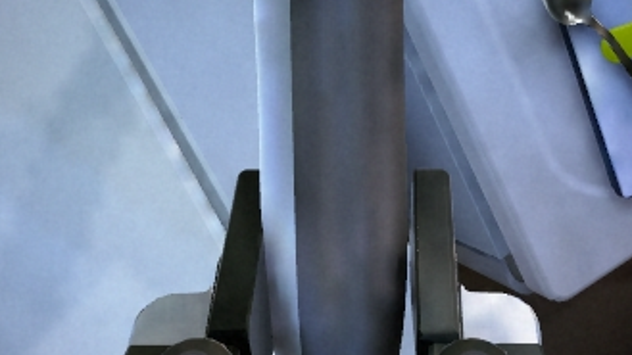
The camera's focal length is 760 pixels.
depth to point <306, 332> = 13.0 cm.
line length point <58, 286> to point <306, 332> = 29.9 cm.
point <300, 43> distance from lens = 11.3 cm.
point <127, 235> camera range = 40.6 cm.
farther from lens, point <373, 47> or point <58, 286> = Point <58, 286>.
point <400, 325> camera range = 13.6 cm.
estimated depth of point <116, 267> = 40.6 cm.
